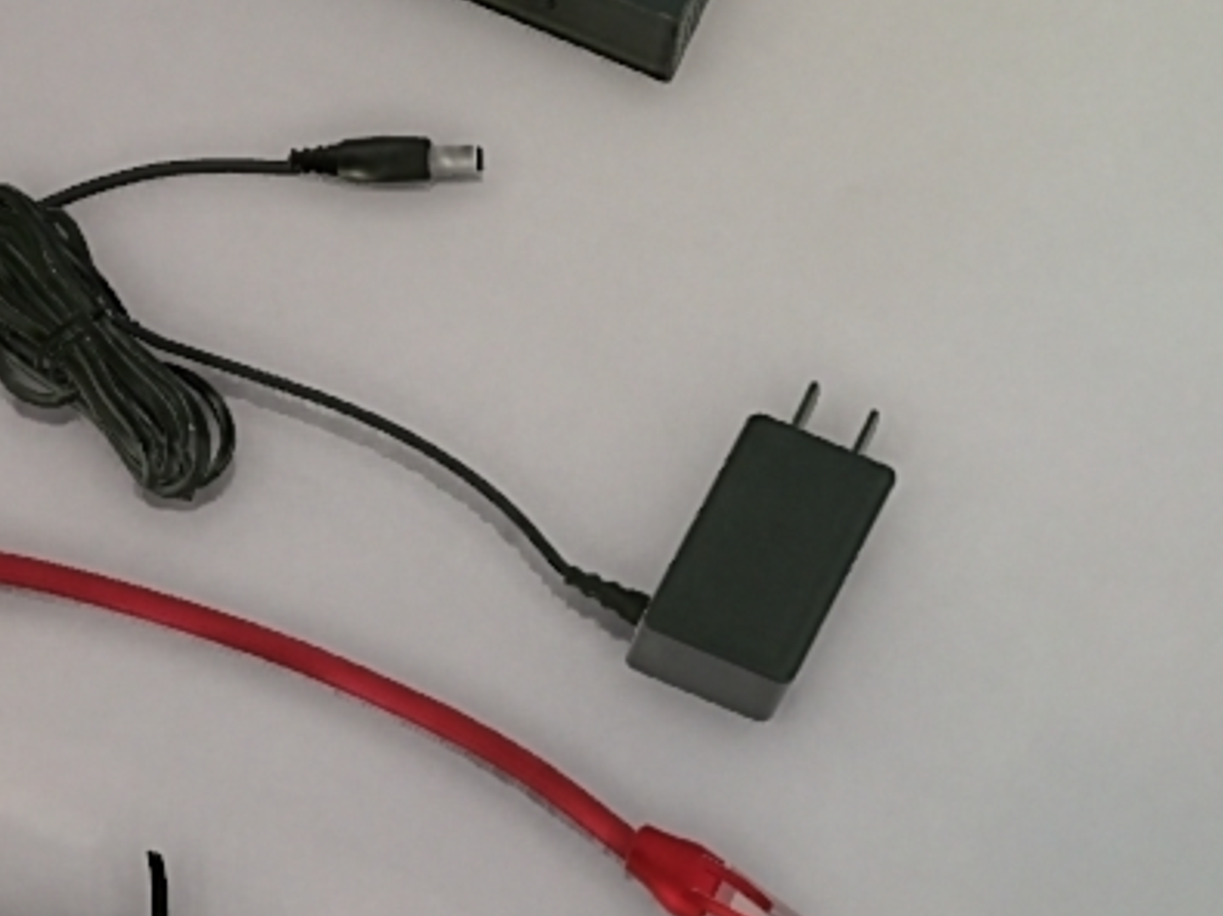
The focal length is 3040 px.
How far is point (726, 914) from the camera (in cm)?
54.9
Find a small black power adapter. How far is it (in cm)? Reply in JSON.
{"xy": [772, 509], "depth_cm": 55.8}
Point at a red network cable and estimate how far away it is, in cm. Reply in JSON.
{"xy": [85, 592], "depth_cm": 55.4}
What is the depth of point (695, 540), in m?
0.554
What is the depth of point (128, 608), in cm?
55.5
